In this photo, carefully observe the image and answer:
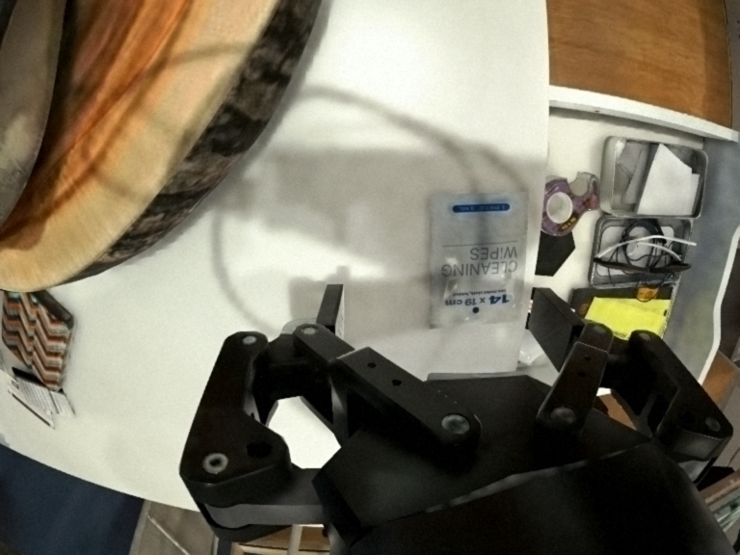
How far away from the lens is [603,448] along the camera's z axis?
0.217ft

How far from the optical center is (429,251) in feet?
0.650

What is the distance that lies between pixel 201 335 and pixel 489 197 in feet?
0.643

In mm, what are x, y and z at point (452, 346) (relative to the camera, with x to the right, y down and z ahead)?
(51, 43, 222)

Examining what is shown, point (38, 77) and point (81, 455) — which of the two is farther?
point (81, 455)

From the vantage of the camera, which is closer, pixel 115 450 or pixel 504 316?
pixel 504 316

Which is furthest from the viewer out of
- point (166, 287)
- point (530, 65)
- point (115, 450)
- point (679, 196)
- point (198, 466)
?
point (679, 196)

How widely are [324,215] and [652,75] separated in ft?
3.893

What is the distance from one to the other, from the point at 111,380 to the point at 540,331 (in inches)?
12.24

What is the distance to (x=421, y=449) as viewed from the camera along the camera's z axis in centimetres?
7.1

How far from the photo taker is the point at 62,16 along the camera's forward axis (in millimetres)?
62

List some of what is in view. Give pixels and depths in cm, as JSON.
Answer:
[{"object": "card", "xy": [49, 398], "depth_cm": 25.7}, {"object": "grey folded sheet", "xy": [631, 165], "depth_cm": 30.5}, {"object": "zigzag patterned case", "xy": [29, 337], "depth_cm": 21.5}, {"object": "wipe sachet", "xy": [483, 282], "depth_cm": 20.3}, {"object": "white angular sheet", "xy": [664, 188], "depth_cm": 30.2}, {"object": "purple tape dispenser", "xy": [566, 222], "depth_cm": 31.0}]

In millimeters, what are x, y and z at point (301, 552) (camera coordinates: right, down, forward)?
(-255, 1017, 1073)

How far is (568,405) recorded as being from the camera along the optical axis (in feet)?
0.239

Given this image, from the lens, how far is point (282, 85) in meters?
0.142

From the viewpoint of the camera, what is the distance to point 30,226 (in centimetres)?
12.2

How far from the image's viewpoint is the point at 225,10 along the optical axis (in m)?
0.097

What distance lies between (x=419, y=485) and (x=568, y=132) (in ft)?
1.148
